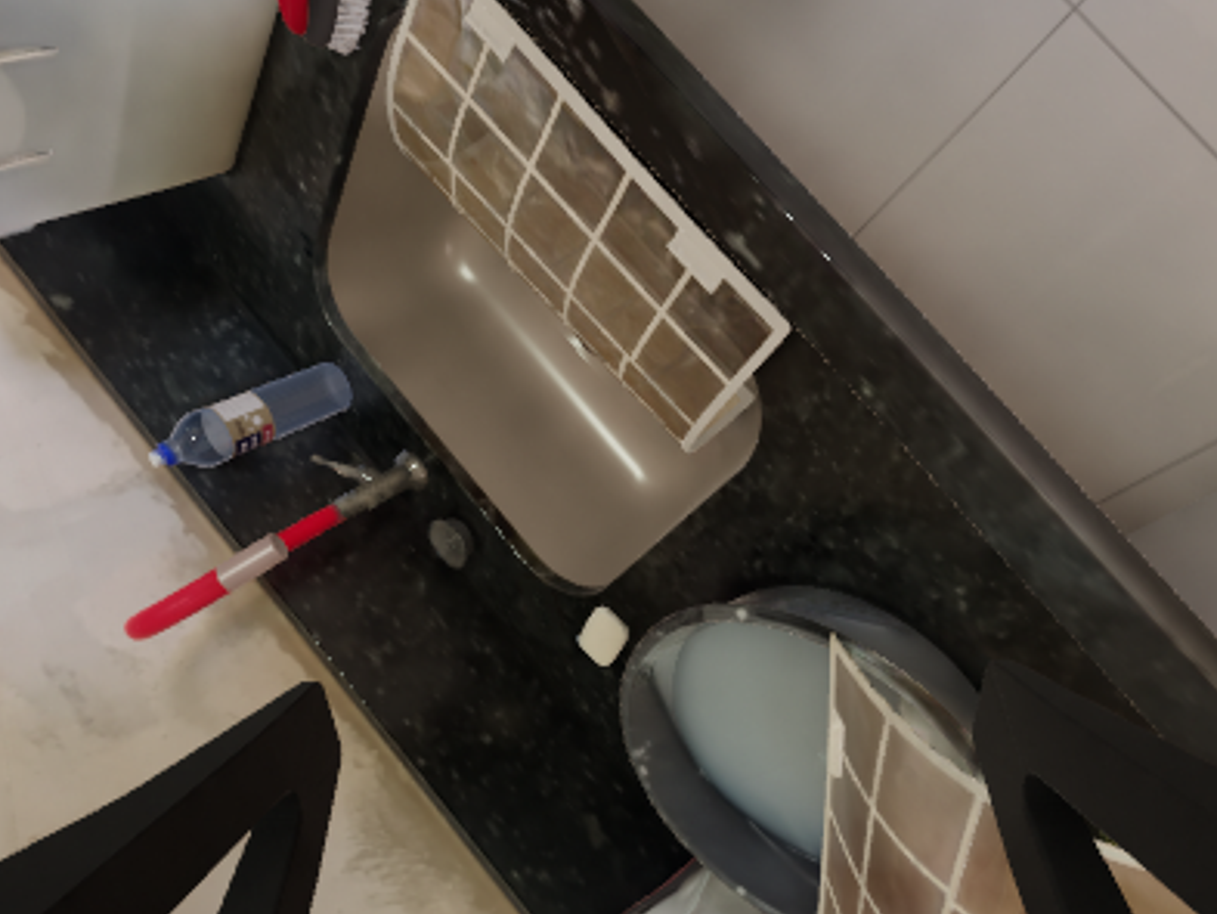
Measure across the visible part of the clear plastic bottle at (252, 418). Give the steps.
Actual size ≈ 19.7 cm
Edge pixels: (179, 448), (347, 381)
Size in the image = √((347 - 179)² + (448 - 381)²) = 181 px
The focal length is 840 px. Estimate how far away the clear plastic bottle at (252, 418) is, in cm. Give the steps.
Depth = focal length × actual size / size in the image = 840 × 19.7 / 181 = 91.4 cm
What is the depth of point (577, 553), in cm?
94.4
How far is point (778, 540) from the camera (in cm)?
68.0
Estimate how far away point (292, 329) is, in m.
0.993
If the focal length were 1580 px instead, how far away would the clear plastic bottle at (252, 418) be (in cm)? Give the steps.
Depth = focal length × actual size / size in the image = 1580 × 19.7 / 181 = 172.0 cm
